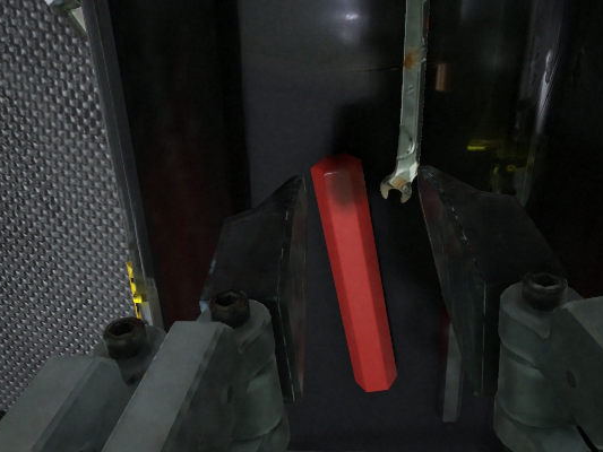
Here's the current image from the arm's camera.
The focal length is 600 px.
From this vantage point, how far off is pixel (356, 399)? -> 377 mm
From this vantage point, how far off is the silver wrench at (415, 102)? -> 280 mm
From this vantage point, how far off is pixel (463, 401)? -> 374 mm
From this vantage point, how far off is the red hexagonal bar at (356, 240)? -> 296 mm
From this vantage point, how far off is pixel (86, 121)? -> 299 mm
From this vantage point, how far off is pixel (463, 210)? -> 100 mm
